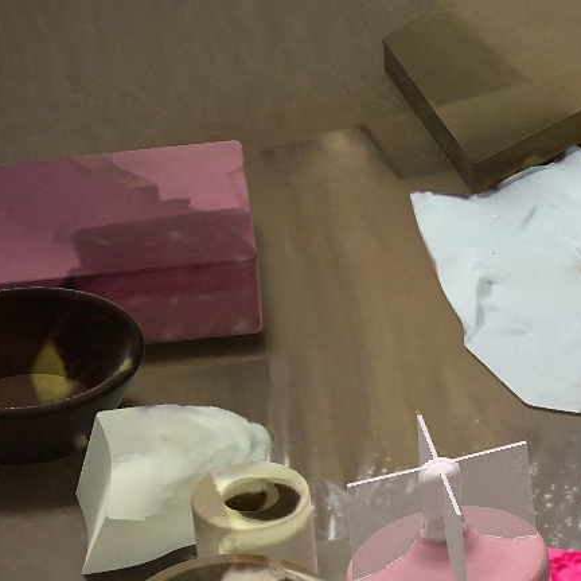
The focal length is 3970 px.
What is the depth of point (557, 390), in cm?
194.1
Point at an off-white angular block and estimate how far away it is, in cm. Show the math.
Location: (155, 498)
Opposite edges: (169, 404), (181, 547)
Apparent span = sqrt((181 - 169)^2 + (547 - 404)^2) = 144 px
Real span ≈ 6.7 cm
Depth = focal length * real span / apparent span = 3970 * 6.7 / 144 = 184.7 cm
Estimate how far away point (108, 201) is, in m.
2.023
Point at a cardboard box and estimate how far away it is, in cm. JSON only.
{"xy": [479, 90], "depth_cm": 215.8}
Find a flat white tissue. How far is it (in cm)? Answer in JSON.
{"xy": [580, 299], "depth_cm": 201.1}
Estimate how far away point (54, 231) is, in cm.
199.9
